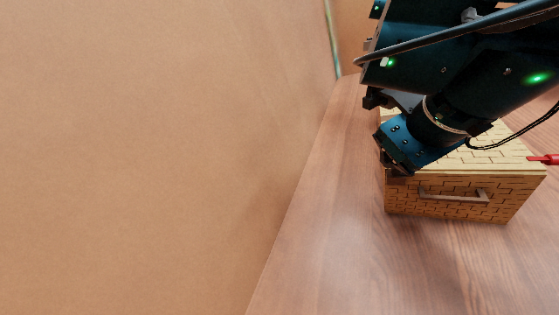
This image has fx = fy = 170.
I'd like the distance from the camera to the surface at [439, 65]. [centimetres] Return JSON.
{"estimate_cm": 12.2}
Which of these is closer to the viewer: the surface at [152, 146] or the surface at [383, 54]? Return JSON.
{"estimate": "surface at [383, 54]"}
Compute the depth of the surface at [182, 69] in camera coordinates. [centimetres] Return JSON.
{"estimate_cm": 27.5}
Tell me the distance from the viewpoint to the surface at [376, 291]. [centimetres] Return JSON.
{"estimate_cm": 30.8}
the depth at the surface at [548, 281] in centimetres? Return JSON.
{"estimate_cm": 25.2}
